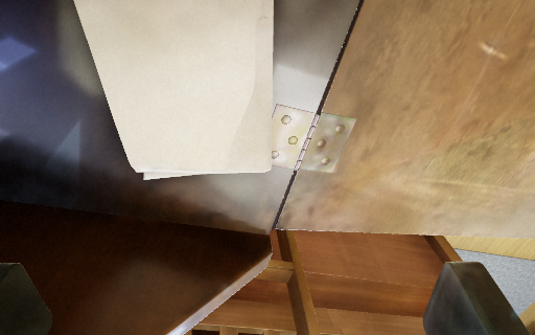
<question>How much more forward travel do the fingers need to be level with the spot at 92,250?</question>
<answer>8.7 centimetres</answer>
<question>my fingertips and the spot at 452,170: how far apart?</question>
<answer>25.3 centimetres</answer>
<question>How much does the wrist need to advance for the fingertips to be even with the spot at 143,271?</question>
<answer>7.9 centimetres</answer>
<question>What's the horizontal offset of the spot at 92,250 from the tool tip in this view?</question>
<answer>9.9 centimetres left</answer>
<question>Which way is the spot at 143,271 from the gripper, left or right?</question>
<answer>Left</answer>
